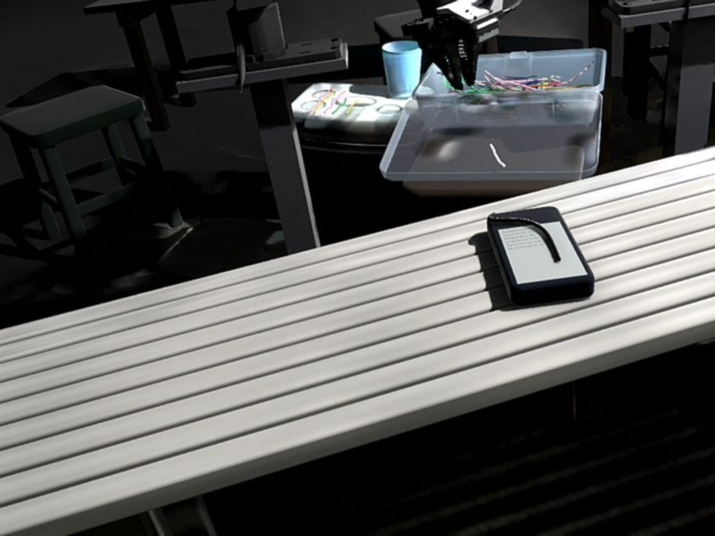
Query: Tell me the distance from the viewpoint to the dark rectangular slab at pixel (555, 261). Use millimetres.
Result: 652
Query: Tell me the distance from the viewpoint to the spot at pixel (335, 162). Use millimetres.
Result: 1333
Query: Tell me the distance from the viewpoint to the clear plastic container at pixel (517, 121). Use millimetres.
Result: 1005
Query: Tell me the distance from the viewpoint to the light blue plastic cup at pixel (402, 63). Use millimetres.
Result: 1320
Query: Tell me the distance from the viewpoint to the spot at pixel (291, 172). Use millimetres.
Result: 988
